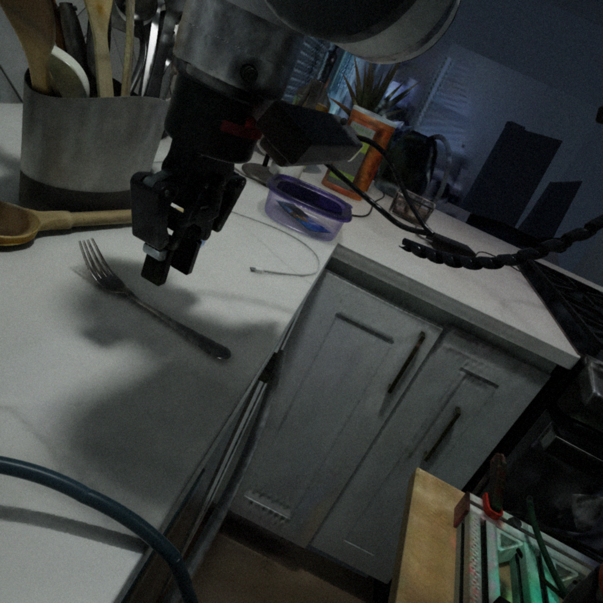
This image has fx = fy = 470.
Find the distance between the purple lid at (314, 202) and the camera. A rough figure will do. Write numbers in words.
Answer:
eighty-nine centimetres
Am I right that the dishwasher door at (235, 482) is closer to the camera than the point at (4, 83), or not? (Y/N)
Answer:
Y
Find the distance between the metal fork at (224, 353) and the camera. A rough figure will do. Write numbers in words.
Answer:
forty-five centimetres
